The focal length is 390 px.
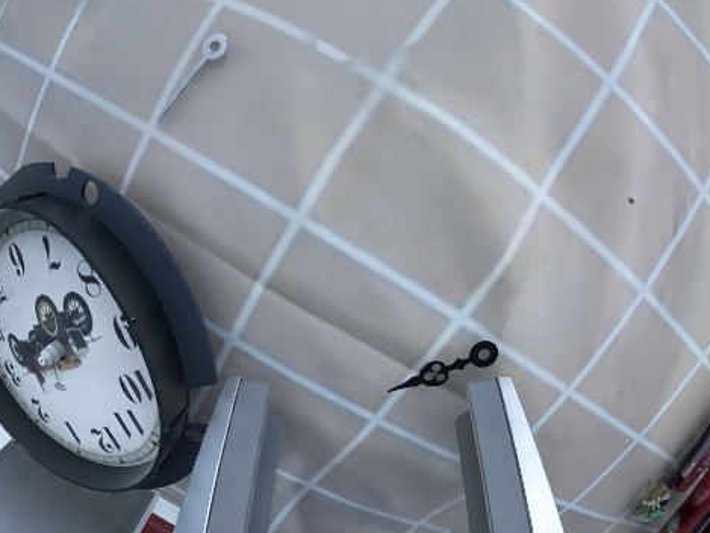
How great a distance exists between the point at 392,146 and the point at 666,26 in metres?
0.10

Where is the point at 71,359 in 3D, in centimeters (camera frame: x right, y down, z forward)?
(-9.4, 2.9, 10.3)

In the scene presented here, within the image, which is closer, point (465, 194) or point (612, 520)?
point (465, 194)

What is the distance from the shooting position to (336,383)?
0.12m

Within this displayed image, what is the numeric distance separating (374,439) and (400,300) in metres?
0.05

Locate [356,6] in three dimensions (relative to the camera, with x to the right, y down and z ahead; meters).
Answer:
(0.000, -0.071, 0.090)

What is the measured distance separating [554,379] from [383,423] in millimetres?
60

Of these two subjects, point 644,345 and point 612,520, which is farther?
point 612,520

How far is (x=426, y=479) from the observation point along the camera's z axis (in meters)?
0.13

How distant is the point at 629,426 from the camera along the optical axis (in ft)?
0.39

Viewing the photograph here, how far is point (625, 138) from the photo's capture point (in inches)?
3.69

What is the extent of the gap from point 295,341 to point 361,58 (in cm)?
8.3

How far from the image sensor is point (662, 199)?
3.82 inches

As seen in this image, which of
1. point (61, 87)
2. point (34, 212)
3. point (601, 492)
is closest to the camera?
point (34, 212)

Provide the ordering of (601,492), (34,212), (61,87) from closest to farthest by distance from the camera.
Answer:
(34,212) < (61,87) < (601,492)

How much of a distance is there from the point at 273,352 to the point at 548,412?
97 millimetres

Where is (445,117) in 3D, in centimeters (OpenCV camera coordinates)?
(2.4, -4.0, 9.7)

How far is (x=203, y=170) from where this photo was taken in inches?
4.08

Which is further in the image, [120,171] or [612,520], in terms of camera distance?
[612,520]

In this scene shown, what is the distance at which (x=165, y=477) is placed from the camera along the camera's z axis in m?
0.11

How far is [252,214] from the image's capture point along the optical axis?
10.6 cm

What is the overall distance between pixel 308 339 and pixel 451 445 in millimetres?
63

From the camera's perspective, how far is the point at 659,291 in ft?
0.34
